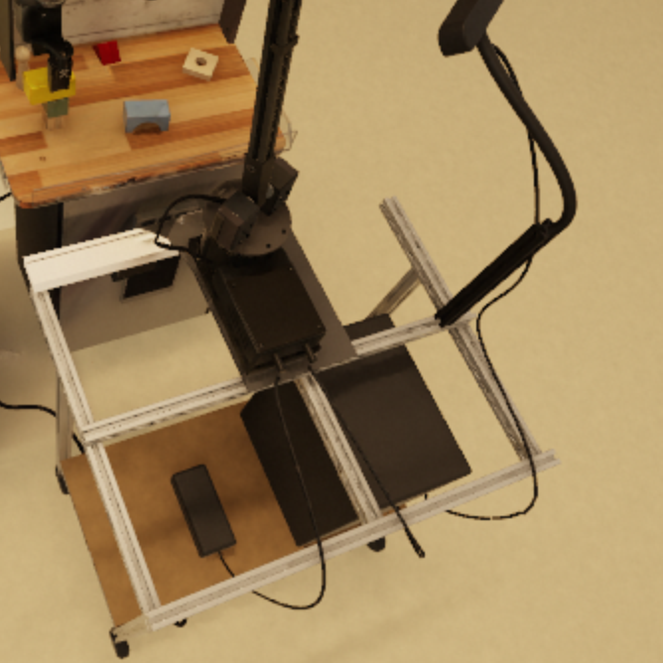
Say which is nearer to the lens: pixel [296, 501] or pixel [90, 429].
pixel [90, 429]
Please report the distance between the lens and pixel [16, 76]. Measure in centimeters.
about 88.3 centimeters
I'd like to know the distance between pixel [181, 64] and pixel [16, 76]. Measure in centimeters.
about 24.2 centimeters
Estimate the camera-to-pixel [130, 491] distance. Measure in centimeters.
about 106.6 centimeters
